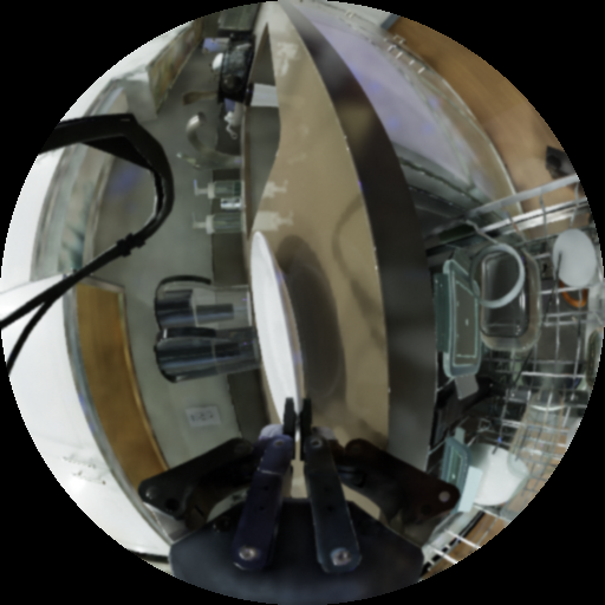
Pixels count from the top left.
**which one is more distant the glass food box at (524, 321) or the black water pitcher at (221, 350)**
the black water pitcher

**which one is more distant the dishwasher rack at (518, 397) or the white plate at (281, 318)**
the dishwasher rack

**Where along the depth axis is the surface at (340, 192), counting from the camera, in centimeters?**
approximately 10.0 cm

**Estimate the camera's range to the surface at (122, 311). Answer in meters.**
approximately 0.506 m

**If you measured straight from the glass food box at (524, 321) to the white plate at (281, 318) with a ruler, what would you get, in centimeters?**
approximately 27.1 cm

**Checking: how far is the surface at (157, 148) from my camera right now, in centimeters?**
approximately 3.8 cm

